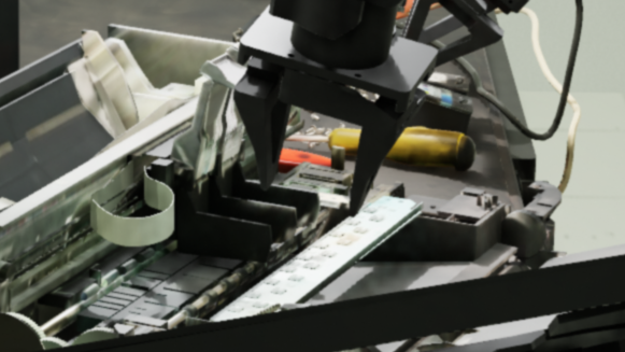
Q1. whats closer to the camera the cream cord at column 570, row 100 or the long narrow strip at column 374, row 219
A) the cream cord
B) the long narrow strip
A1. B

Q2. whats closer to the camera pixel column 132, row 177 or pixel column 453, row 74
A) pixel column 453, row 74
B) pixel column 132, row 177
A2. B

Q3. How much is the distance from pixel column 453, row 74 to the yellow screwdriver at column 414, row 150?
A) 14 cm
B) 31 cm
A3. A

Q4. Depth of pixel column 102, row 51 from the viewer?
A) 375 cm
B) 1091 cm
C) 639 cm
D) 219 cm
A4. D

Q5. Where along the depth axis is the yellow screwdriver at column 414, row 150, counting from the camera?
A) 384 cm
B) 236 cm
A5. B

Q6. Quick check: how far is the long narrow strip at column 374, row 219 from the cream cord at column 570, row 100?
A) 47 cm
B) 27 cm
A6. A

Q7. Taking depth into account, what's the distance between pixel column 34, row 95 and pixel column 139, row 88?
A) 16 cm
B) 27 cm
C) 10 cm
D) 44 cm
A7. C

